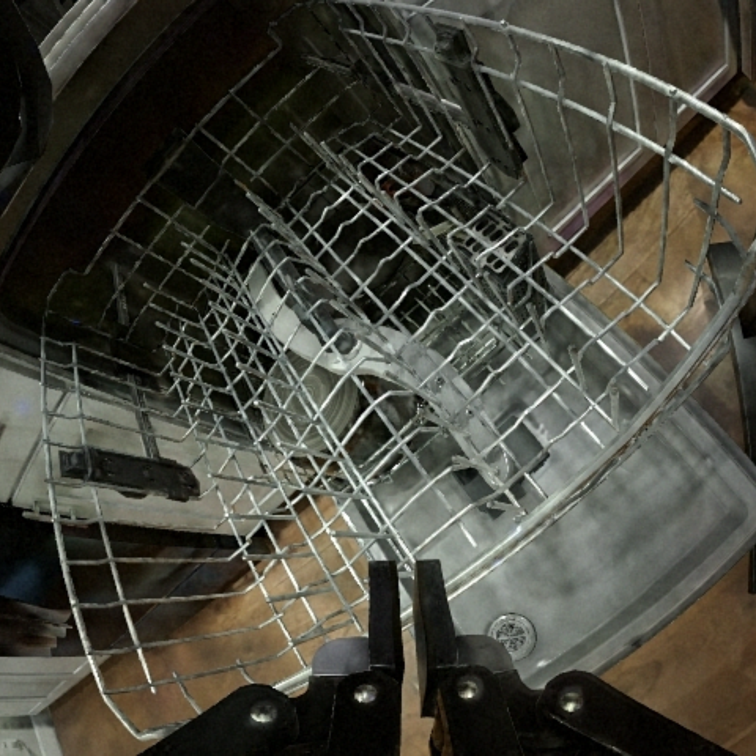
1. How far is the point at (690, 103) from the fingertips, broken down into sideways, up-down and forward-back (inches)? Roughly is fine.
5 in to the right, 7 in up, 3 in forward.
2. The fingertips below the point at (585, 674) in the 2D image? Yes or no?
No.
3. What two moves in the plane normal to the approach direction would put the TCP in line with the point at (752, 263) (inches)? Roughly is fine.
5 in to the right, 4 in up.
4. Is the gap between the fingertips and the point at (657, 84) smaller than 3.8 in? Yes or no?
No.
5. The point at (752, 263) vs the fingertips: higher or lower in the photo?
Higher.
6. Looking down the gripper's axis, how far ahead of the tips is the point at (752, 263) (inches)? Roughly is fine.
2 in.
